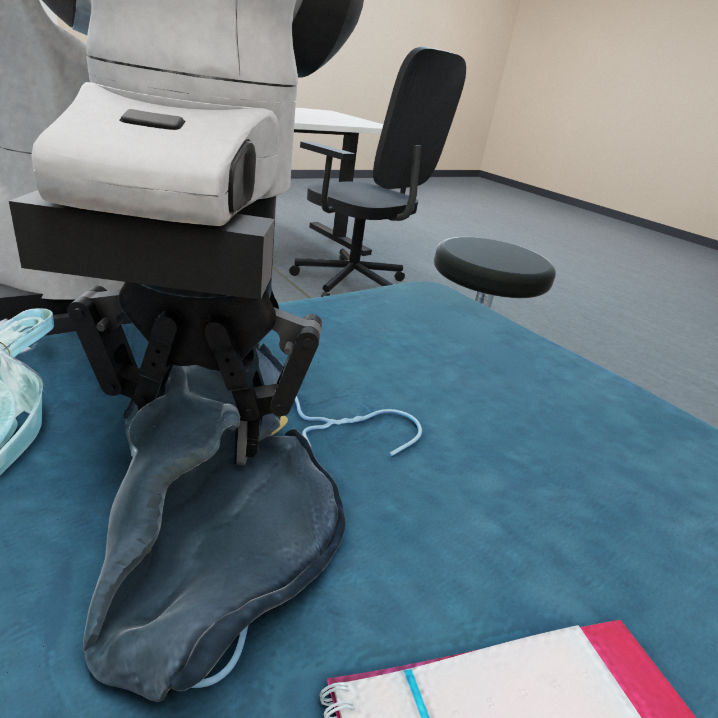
How far back from the lens is the dark grey pouch near (x=239, y=551) in centimeters? Number only. 28.3
Less than 260 cm between the lens and the round stool near (x=531, y=270)? yes
What's the distance to the surface at (x=254, y=185) from the camera position in centimeters? Number only. 21.3
Please compute the straight-line distance between the round stool near (x=531, y=270) and the surface at (x=699, y=609). In centimeters, please. Number only. 109.7
i need the depth for the light blue hanger near (x=409, y=415)
In centimeters, please. Number only. 46.0
What's the distance between the dark grey pouch near (x=239, y=551) and the light blue hanger near (x=409, y=415) in centimeters? Number only. 21.6
